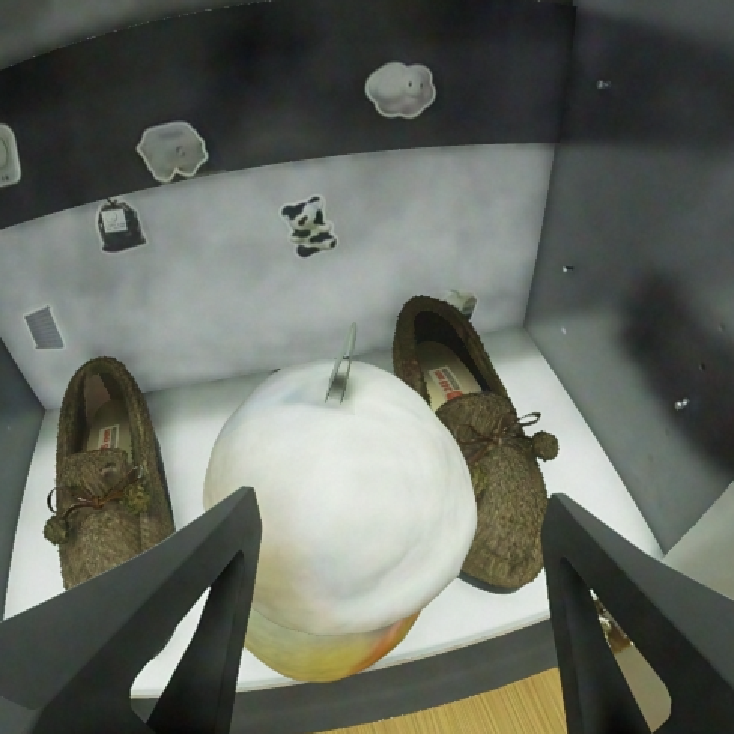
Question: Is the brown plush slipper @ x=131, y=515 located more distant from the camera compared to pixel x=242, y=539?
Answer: yes

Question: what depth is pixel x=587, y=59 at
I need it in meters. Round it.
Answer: 0.28m

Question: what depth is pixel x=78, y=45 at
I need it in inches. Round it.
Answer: 9in

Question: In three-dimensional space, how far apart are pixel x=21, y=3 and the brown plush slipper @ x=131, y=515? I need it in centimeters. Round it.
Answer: 34cm

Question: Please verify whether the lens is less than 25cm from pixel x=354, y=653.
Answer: yes

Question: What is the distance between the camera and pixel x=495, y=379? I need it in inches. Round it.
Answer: 14in

